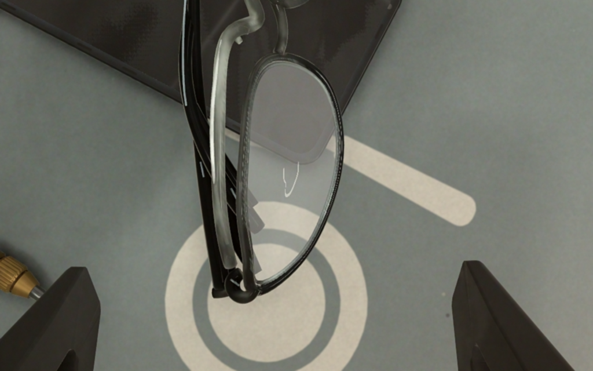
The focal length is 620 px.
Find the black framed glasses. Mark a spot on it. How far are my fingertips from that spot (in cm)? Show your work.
Where the fingertips would meet: at (273, 283), depth ≈ 12.1 cm
Black framed glasses: at (266, 195), depth ≈ 15.7 cm
Forward = object depth - fingertip depth = 15.7 - 12.1 = 3.6 cm
Right of the fingertips ≈ -0.3 cm
Down from the fingertips ≈ -1.7 cm
Straight-line distance = sqrt(forward^2 + right^2 + down^2) = sqrt(3.6^2 + (-0.3)^2 + (-1.7)^2) = 4.0 cm
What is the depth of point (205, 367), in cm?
22.6
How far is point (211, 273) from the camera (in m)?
0.169
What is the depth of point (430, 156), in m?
0.228
